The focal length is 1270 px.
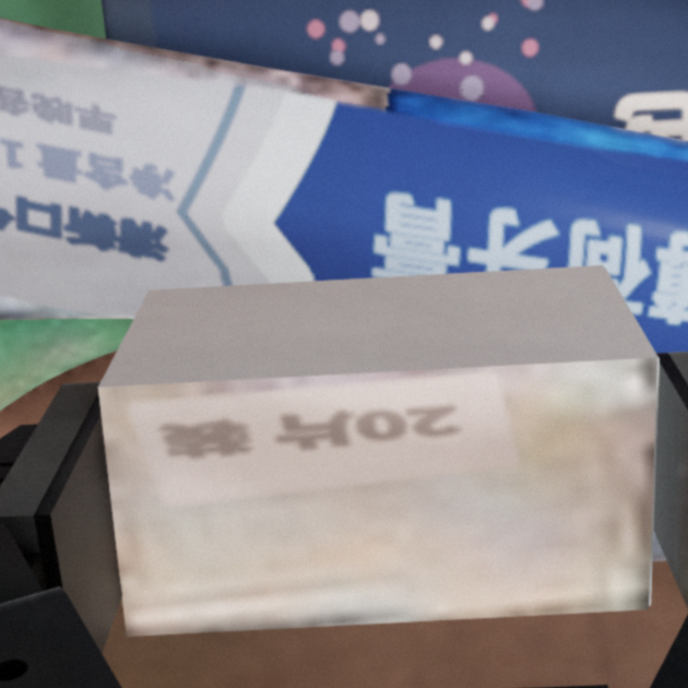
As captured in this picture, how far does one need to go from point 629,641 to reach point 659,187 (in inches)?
3.46

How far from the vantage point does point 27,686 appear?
0.084 metres

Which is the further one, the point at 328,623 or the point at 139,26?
the point at 139,26

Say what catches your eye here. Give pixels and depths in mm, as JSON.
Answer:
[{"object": "small white box", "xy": [487, 484], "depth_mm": 142}]

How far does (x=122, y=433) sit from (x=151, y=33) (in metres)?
0.106

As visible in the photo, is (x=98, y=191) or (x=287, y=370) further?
(x=98, y=191)

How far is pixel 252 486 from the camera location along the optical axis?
0.142 meters

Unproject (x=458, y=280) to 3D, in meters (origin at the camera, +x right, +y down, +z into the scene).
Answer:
(0.015, -0.008, 0.166)

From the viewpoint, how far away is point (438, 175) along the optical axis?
0.211m

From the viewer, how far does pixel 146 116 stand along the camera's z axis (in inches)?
8.61

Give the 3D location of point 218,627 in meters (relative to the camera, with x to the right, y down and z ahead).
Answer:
(-0.015, 0.033, 0.149)

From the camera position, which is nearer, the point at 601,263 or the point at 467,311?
the point at 467,311

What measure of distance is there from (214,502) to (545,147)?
0.097 meters

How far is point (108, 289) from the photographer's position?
231 mm

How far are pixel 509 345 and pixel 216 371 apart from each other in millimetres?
33

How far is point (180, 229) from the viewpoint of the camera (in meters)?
0.222

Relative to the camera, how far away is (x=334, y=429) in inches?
5.50

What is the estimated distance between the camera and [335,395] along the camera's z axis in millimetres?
138
